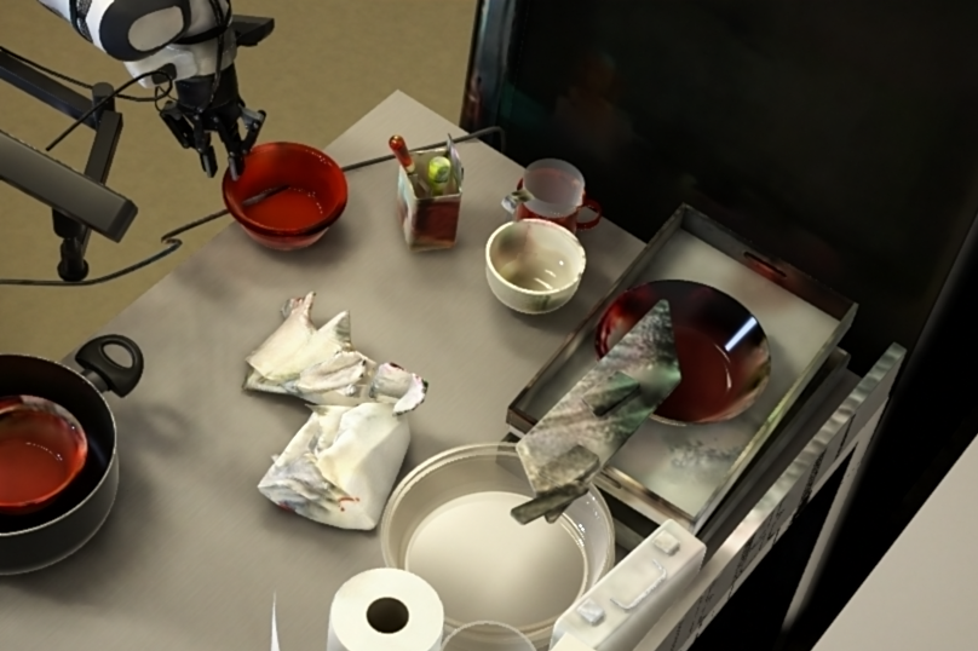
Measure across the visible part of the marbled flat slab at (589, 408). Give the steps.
Real size ≈ 9.4 cm
Edge pixels: (570, 389), (624, 443)
Size in the image = √((624 − 570)² + (443 − 389)²) = 76 px
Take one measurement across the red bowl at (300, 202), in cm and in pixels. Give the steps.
Real size ≈ 15.7 cm
Edge pixels: (221, 188), (347, 188)
Size in the image = 347 − 221 = 126 px
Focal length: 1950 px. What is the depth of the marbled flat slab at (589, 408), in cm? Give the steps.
Distance from the camera = focal length × real size / size in the image = 1950 × 9.4 / 76 = 241.2 cm
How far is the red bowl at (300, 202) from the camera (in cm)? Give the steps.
Distance from the camera = focal length × real size / size in the image = 1950 × 15.7 / 126 = 243.0 cm
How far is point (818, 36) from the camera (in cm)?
229.0
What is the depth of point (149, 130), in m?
3.838
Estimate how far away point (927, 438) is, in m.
3.328
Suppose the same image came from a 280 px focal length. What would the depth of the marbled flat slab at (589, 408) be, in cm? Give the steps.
Distance from the camera = focal length × real size / size in the image = 280 × 9.4 / 76 = 34.6 cm
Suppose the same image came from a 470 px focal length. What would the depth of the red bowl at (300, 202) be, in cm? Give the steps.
Distance from the camera = focal length × real size / size in the image = 470 × 15.7 / 126 = 58.6 cm
